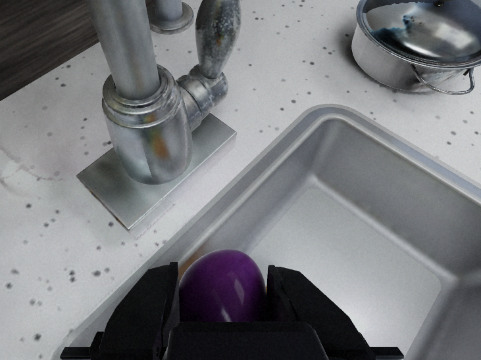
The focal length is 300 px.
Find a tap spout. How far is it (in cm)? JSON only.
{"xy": [121, 41], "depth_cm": 10.5}
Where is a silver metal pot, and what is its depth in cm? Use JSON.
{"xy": [407, 77], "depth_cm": 21.7}
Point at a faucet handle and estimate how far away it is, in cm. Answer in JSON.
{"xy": [211, 83], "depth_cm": 17.2}
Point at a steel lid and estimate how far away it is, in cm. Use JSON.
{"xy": [418, 12], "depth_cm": 20.9}
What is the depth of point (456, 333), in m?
0.195
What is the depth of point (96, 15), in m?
0.098
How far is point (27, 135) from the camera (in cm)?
21.7
